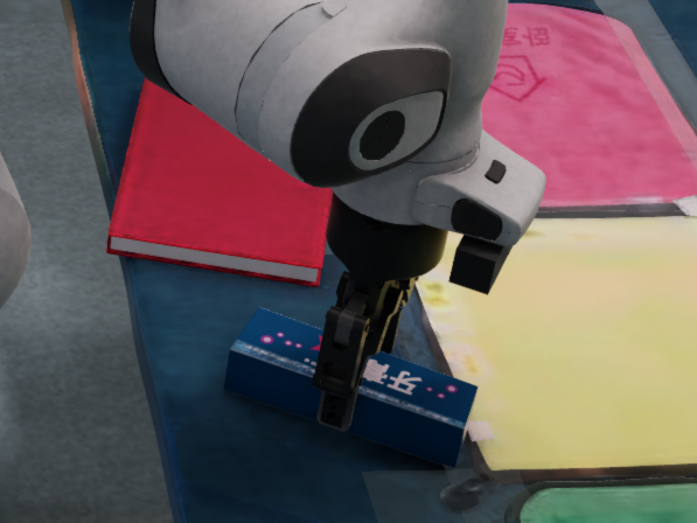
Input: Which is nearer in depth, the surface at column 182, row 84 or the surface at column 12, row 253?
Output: surface at column 12, row 253
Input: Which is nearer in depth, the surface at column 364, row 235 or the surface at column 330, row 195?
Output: surface at column 364, row 235
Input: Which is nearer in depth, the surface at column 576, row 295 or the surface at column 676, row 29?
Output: surface at column 576, row 295
